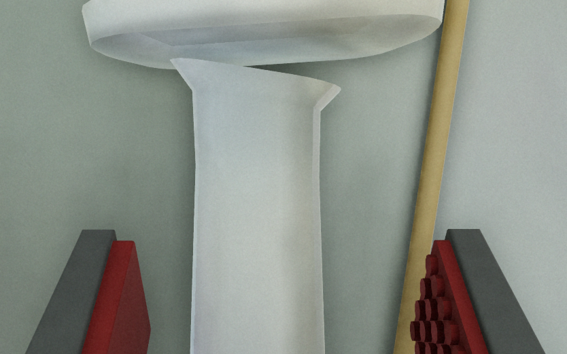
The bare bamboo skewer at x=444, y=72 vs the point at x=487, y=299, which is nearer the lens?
The point at x=487, y=299
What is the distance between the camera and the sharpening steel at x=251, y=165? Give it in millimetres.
89 millimetres
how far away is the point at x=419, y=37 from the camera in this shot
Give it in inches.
4.2 inches
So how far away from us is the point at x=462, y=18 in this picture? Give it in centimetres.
11.9 centimetres
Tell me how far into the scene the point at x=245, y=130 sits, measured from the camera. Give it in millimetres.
89 millimetres
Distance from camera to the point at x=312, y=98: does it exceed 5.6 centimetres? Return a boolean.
True
